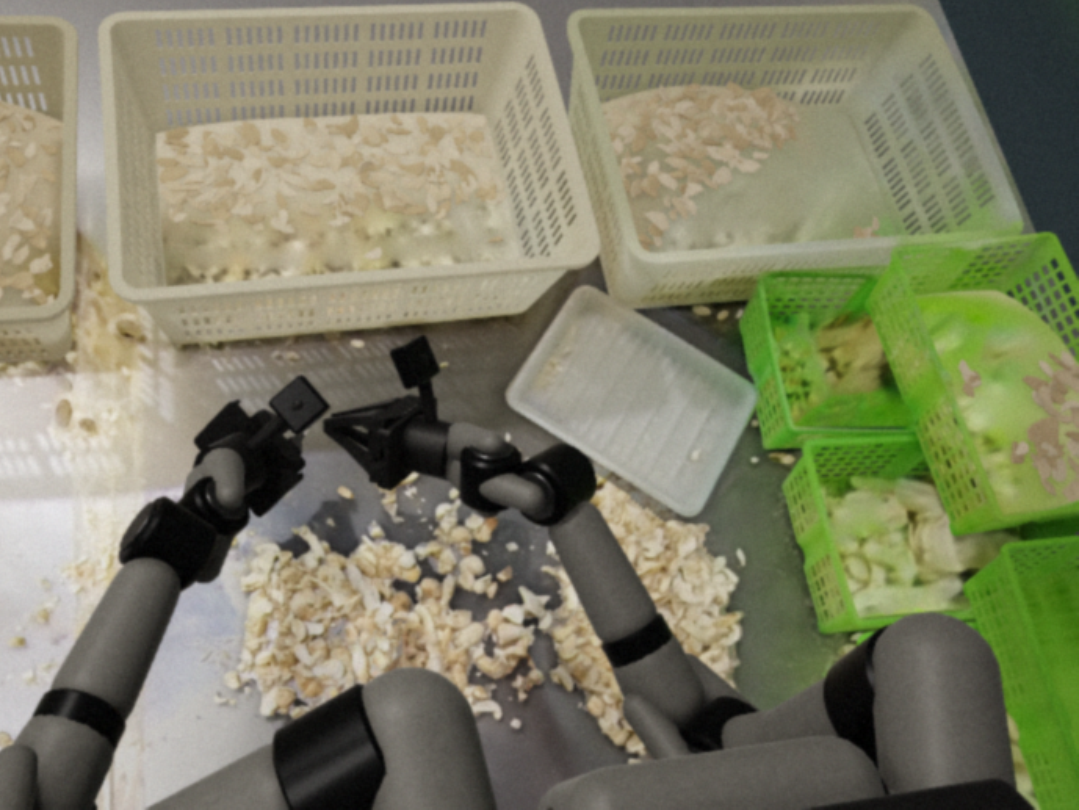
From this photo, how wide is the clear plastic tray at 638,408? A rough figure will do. Approximately 0.3m.
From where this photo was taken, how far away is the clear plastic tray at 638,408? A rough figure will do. I'd say 1.3m.
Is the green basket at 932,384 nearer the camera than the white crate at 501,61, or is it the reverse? Pretty sure it's the green basket.
